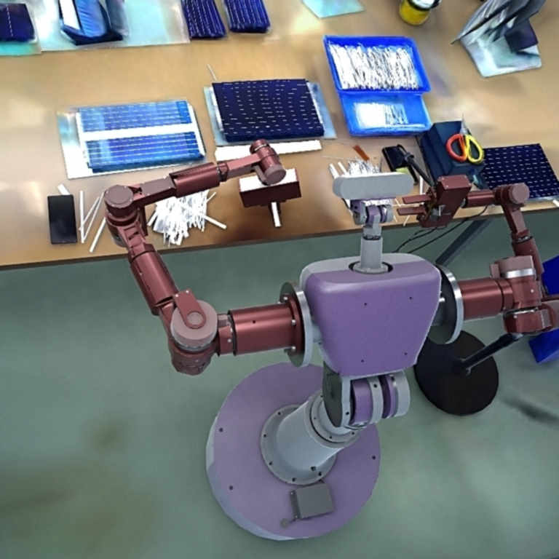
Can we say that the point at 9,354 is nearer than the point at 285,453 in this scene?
No

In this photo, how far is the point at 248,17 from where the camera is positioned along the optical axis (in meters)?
2.008

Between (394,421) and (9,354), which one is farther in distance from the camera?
(394,421)

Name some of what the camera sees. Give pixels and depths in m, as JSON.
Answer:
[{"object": "black phone", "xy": [60, 228], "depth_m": 1.559}, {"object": "solar cell sheet", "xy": [242, 112], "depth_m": 1.825}, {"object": "silver ribbons", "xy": [381, 73], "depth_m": 1.961}, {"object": "glass plate", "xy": [72, 151], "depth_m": 1.673}]

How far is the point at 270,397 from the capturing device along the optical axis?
1940 millimetres

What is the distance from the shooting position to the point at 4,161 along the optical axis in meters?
1.621

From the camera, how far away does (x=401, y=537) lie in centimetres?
212.3

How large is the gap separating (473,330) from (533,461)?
0.575 m

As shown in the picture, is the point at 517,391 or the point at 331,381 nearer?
the point at 331,381

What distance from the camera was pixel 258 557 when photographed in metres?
2.001

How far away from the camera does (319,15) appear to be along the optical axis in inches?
83.39

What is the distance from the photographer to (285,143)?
1.832m

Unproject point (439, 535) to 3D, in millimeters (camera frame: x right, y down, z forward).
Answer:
(589, 944, 2153)

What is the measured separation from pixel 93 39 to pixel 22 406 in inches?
49.74

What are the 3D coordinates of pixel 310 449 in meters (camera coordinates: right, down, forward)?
(0.084, 0.460, 1.581)

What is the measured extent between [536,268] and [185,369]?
1.018 meters

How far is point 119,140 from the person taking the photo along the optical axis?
1697 millimetres

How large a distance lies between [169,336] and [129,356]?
116.4cm
